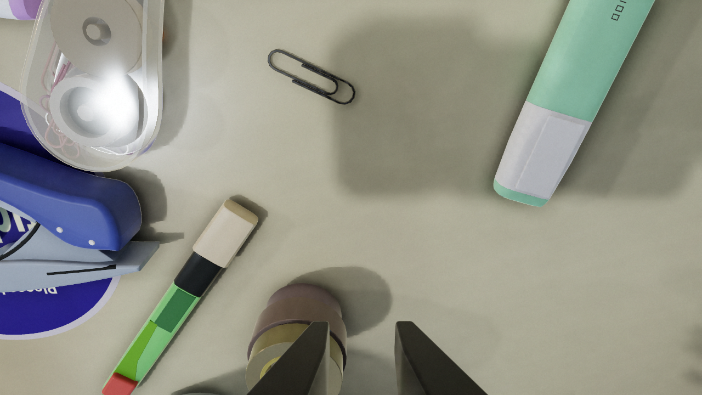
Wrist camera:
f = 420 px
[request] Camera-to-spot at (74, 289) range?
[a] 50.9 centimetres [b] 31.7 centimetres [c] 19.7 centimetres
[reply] c
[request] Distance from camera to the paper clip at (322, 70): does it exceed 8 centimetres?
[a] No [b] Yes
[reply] b
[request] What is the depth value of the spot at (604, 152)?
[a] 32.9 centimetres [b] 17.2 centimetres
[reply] b
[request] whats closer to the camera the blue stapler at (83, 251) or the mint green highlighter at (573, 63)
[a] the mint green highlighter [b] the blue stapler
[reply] a
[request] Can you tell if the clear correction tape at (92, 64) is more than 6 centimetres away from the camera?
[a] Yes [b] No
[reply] a
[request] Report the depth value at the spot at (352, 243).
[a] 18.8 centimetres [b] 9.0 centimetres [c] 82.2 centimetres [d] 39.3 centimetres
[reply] a
